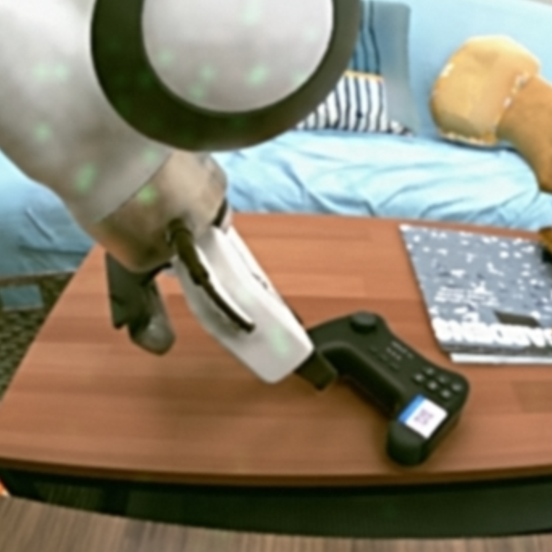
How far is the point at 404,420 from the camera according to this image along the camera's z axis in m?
0.339

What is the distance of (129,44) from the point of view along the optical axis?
14.3cm

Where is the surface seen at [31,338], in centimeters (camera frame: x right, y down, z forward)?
(-47.8, 10.3, 86.9)

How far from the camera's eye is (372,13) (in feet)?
3.787

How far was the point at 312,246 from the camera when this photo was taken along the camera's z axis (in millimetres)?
635

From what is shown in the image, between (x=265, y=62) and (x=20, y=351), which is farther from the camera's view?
(x=20, y=351)

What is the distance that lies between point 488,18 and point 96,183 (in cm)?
143.2

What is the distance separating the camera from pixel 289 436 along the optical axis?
0.372 metres

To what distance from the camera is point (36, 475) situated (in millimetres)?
364

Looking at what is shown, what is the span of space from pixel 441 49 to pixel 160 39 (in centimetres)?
137.7

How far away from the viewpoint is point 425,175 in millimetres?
990

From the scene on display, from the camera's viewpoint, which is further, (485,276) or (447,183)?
(447,183)

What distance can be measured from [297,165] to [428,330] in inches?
23.80

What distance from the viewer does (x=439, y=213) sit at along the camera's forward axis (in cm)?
94.1

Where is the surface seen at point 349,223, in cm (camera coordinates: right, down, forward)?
(10.4, -7.6, 69.4)

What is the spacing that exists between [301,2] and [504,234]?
640mm

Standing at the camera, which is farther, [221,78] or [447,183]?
[447,183]
